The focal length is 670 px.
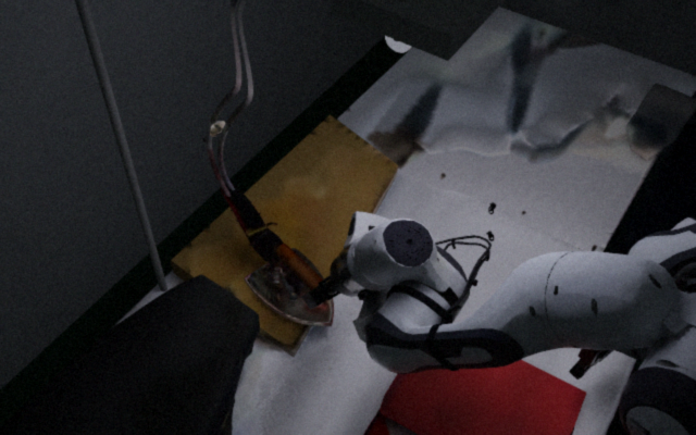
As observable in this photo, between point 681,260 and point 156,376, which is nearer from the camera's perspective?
point 681,260

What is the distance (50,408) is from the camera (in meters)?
1.03

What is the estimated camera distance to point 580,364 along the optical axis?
1221mm

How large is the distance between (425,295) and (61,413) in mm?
581

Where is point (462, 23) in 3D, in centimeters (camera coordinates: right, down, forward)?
(9.5, -16.1, 55.8)

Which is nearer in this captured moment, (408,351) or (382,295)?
(408,351)

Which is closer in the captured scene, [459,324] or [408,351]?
[459,324]

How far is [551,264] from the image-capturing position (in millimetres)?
753

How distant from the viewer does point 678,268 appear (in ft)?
3.21

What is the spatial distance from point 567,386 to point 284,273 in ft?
1.96

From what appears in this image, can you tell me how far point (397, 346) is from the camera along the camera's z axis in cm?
89.1

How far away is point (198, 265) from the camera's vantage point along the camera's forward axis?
142.8 centimetres

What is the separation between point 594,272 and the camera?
2.304 ft

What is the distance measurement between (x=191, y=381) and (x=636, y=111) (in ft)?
4.73

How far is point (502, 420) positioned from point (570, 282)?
60.8 cm

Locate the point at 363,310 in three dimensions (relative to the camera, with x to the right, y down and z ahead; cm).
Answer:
(2.5, 14.5, 104.8)

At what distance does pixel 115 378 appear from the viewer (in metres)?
1.05
